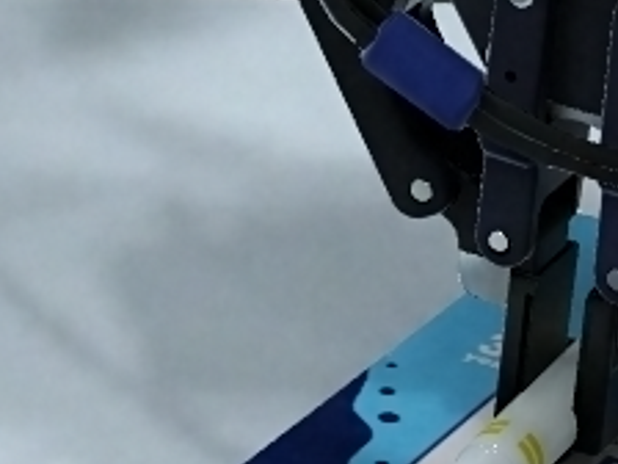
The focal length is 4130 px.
Estimate the distance from the camera to the yellow marker at x=497, y=457. Give it in mm.

~821 mm

The yellow marker at x=497, y=457 from the point at x=161, y=23, distance (mm)?

~286 mm

Could you check which is nearer to the camera, the point at x=78, y=429 or the point at x=128, y=6?

The point at x=78, y=429

Camera-to-point at x=161, y=23 range (mm)?

~1078 mm

Give the depth of the point at x=86, y=227 relative to the camera. Give it in mm.

~978 mm

Range to the point at x=188, y=53 (mm)?

~1063 mm

